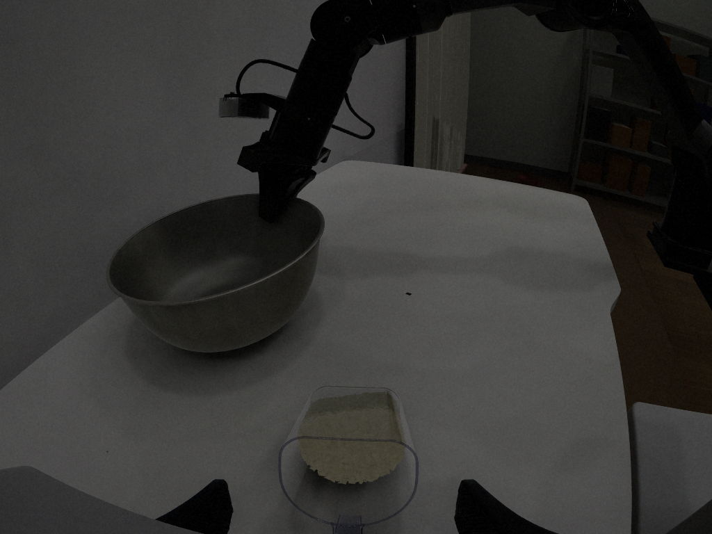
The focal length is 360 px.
**Compared with the silver metal container near 256,274, is the surface at 226,110 farther from the camera?
A) Yes
B) No**
B

**I want the one farther from the camera, the surface at 99,50 or the clear container near 371,507.
A) the clear container near 371,507
B) the surface at 99,50**
B

**Depth check: which is nearer the camera, the surface at 559,370 or the surface at 202,442?
A) the surface at 202,442
B) the surface at 559,370**
A

**Which has the larger distance to the camera, the surface at 39,257 or the surface at 5,236?
A) the surface at 5,236
B) the surface at 39,257**
B

**Find the real distance, not the image one, between the clear container near 371,507 and the silver metal container near 256,274.
A) 14.5 centimetres
B) 64.4 centimetres
C) 30.6 centimetres**
C

**What's the range from the camera to the surface at 9,224?
A) 45.2 centimetres
B) 25.0 centimetres**
B

